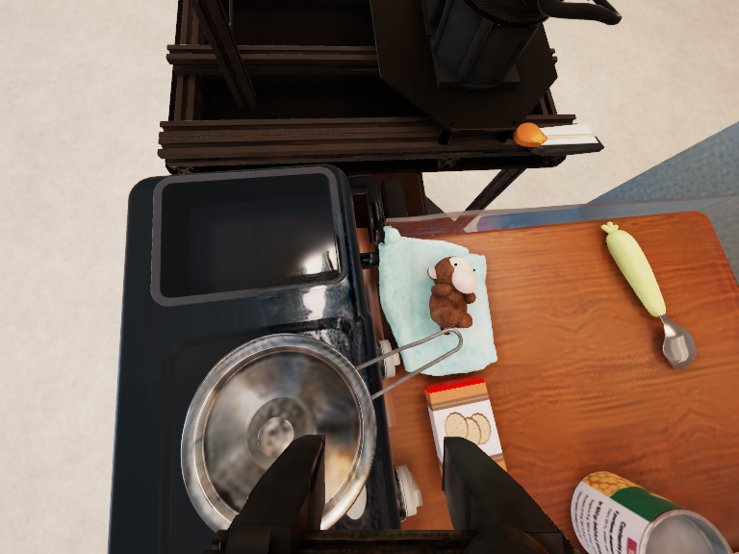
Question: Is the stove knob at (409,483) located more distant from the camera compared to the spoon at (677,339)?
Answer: no

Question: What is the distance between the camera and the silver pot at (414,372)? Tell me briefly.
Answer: I'd estimate 15.7 cm.

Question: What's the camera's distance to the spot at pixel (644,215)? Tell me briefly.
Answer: I'd estimate 29.2 cm.

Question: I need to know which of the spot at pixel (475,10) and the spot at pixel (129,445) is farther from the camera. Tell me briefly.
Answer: I'd go with the spot at pixel (475,10).

